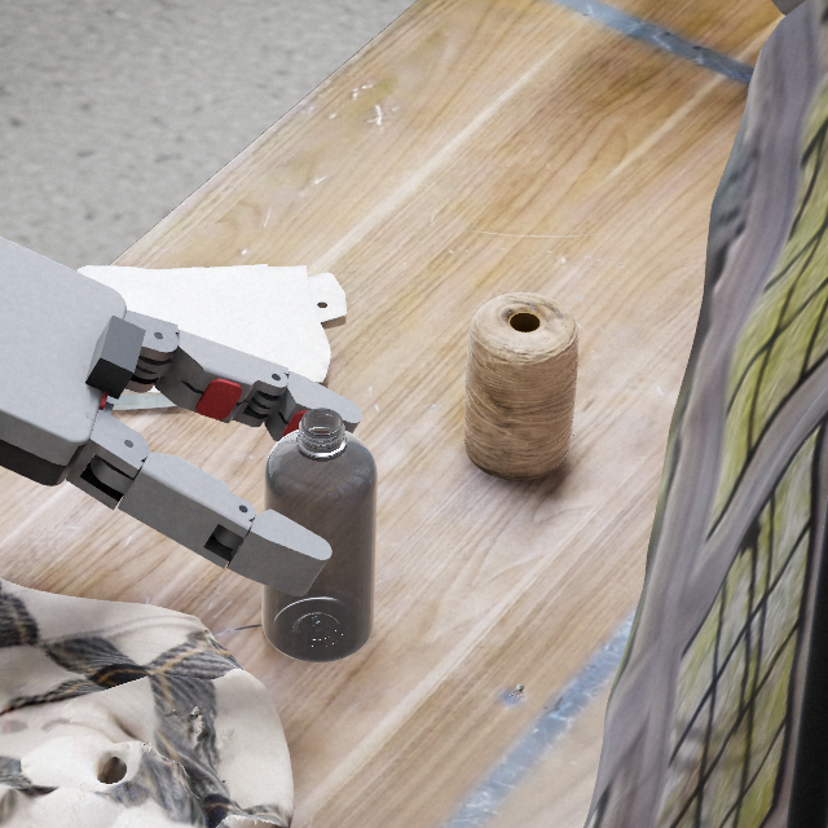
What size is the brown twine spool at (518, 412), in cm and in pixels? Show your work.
Physical span ≈ 12.0 cm
Endpoints: (513, 479), (528, 292)
Apparent span = √((528 − 513)² + (479 − 292)²) = 188 px
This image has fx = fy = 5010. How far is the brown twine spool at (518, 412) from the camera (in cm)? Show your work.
Distance from the camera = focal length × physical span / apparent span = 5010 × 12.0 / 188 = 319.8 cm
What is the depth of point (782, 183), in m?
2.040
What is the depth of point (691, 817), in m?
2.410
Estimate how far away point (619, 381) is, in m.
3.234
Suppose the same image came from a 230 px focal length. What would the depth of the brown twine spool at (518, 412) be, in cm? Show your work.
Distance from the camera = focal length × physical span / apparent span = 230 × 12.0 / 188 = 14.7 cm
